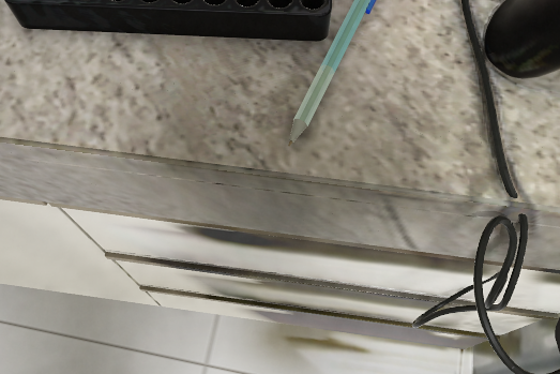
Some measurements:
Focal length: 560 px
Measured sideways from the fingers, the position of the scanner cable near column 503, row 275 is 0.131 metres right.
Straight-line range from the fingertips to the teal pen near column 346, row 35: 0.254 metres.
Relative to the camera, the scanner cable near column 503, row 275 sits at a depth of 0.313 metres.
